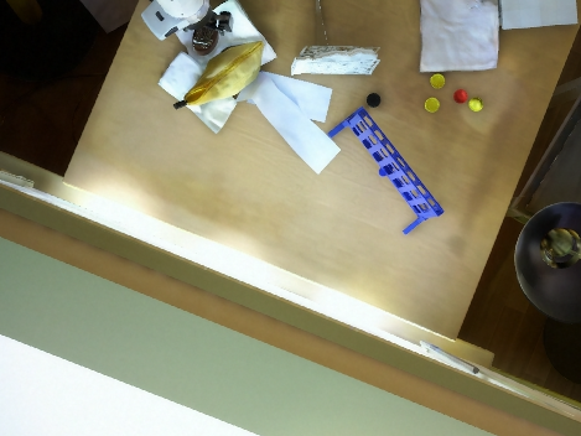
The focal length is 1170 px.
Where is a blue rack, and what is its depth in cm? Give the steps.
Location: (373, 150)
Endpoints: (344, 118), (423, 221)
Size in the image = √((423 - 344)² + (221 - 118)²) = 130 px
Real size ≈ 27.5 cm
Depth = focal length × real size / size in the image = 1170 × 27.5 / 130 = 247.5 cm
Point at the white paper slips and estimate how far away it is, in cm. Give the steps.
Location: (305, 136)
Endpoints: (280, 132), (321, 85)
Size in the image = √((321 - 280)² + (132 - 85)²) = 62 px
Real size ≈ 14.0 cm
Depth = focal length × real size / size in the image = 1170 × 14.0 / 62 = 264.2 cm
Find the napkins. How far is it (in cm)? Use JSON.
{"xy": [358, 55], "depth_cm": 238.6}
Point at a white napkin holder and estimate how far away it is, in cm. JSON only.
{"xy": [315, 65], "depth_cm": 240.7}
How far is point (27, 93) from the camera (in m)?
3.153
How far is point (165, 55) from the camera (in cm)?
248.8
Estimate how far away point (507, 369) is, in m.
3.362
